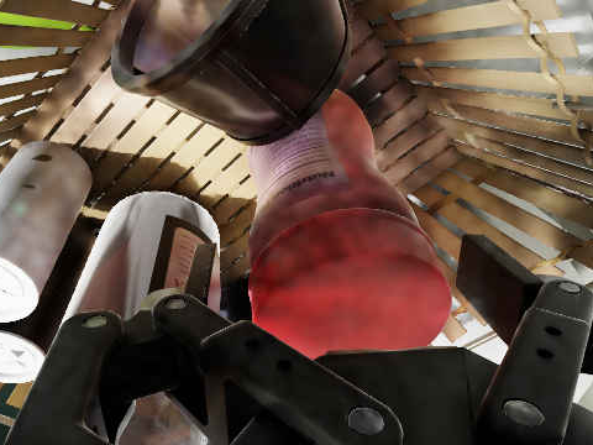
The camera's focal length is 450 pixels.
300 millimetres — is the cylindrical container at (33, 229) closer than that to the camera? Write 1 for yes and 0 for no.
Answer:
1
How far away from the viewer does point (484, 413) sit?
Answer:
74 millimetres.
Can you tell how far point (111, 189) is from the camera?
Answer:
253 millimetres.
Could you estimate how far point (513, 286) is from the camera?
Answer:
131 millimetres.
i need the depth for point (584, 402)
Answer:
534 millimetres.
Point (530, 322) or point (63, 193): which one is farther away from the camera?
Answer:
Point (63, 193).
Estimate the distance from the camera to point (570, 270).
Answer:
329 millimetres.
